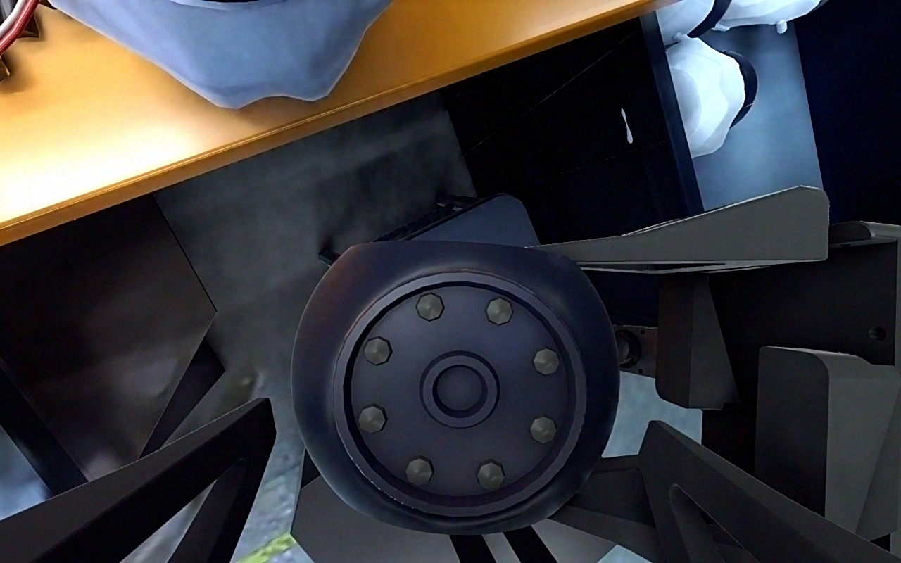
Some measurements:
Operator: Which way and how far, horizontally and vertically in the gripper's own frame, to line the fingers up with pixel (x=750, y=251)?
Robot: Aligning the claw with pixel (x=750, y=251) in the gripper frame takes 7.7 centimetres to the right and 4.2 centimetres up.
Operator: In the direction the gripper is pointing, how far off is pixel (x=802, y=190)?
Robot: Looks like 2.7 centimetres.
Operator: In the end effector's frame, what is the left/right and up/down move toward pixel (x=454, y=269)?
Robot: It's 0.1 centimetres to the left and 4.3 centimetres up.
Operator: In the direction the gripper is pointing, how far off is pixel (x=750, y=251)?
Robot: Looks like 2.2 centimetres.
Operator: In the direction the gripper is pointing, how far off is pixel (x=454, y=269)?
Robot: Looks like 0.6 centimetres.
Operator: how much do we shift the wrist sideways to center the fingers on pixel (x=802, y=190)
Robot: Best guess: 8.9 centimetres to the right.
